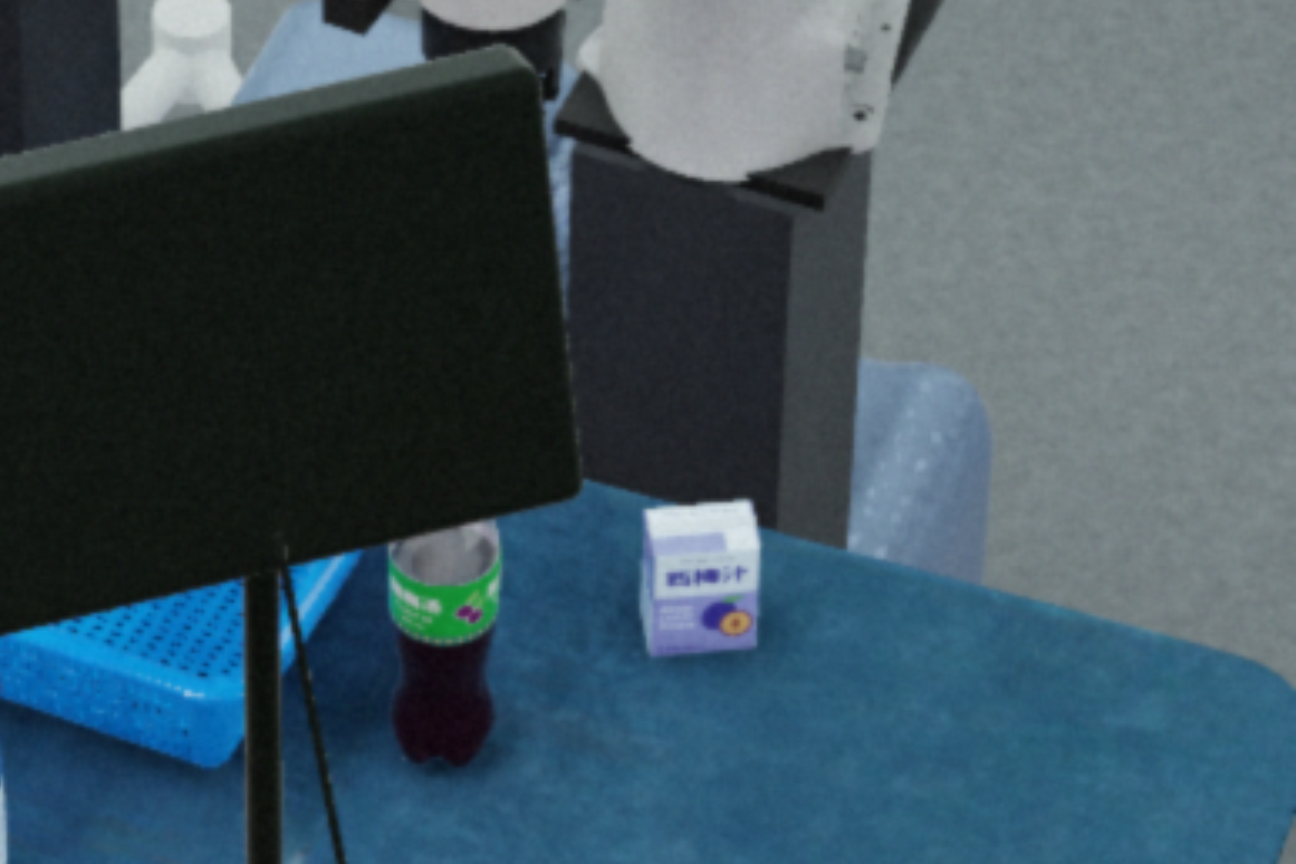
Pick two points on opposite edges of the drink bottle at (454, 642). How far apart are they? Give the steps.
Actual size ~ 5.4 cm
Opposite edges: (396, 642), (491, 642)
Size in the image = 491 - 396 = 95 px
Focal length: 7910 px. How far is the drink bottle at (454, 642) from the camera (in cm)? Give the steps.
Depth = focal length * actual size / size in the image = 7910 * 5.4 / 95 = 449.6 cm
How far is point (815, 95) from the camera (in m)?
4.618
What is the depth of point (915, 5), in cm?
473.7
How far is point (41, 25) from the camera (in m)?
4.831
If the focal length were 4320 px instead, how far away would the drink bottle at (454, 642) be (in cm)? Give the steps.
Depth = focal length * actual size / size in the image = 4320 * 5.4 / 95 = 245.6 cm
